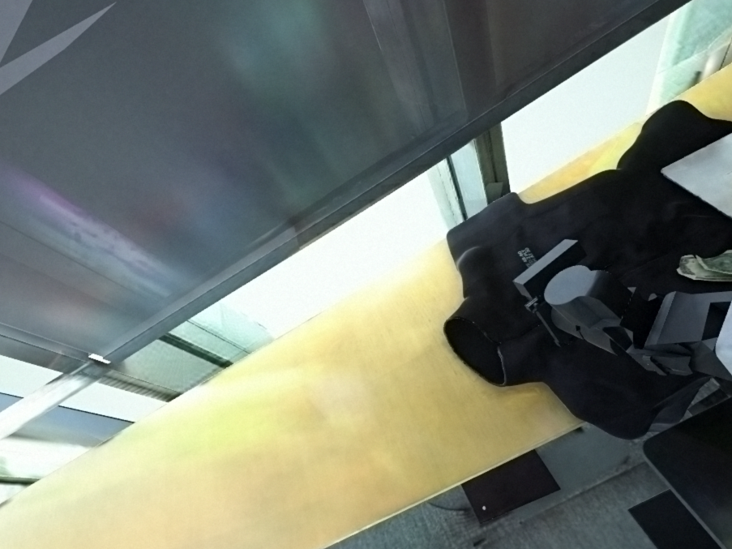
Compute the depth of point column 663, row 349 in camera coordinates. Say it as you would aloud. Thirty-six centimetres.
Quick one: depth of point column 122, row 456? Say it as you would aloud. Eighty-nine centimetres.
Could you figure out which of point column 53, row 542 and point column 665, row 187 is farther away? Point column 53, row 542.
Work out how far point column 122, row 456 is from point column 663, row 349. Say it as you would aloud. One hundred fifteen centimetres.
